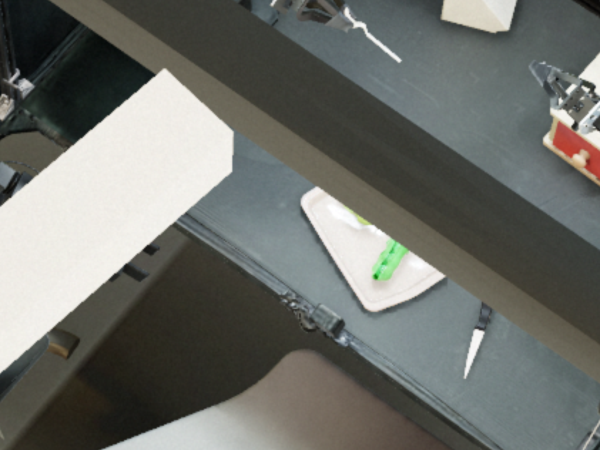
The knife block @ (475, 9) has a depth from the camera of 3.91 m.
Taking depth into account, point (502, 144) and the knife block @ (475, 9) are 0.21 m apart.
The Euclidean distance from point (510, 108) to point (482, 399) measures 0.48 m.
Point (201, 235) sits 3.80 m from the camera.
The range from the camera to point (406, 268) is 3.79 m.
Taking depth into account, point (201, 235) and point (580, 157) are 0.58 m apart.
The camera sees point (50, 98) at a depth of 3.89 m.
